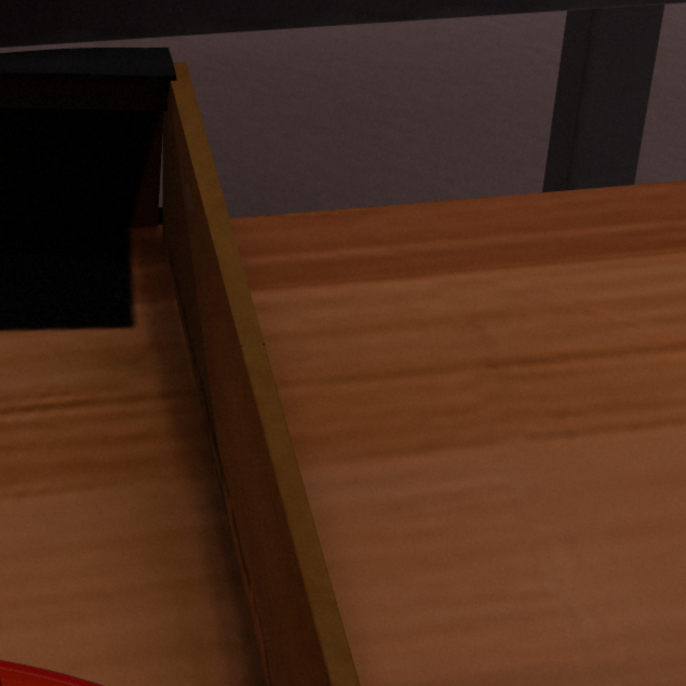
How far back from the lens is point <145, 82> (inches)? Digits only. 10.0
Along the viewing direction, how far away is point <636, 19> (inches)? Digits only. 44.8
How far into the scene is point <180, 166>, counting from the camera (inches)? Digits only. 9.8
Say the depth of point <554, 8>. Give it in inches. Digits only. 16.2
How far off is point <25, 207> from whoever took this picture (inches)? Digits only. 10.6
How far does the camera sit from point <327, 637> (inches)? Digits only. 7.4
need distance point <569, 2> to point <180, 166>
Give it in inches. Digits only. 7.1
Tell me how far into the scene point <569, 2> sits, measured from the camera. Give it in inches. Digits only. 16.2
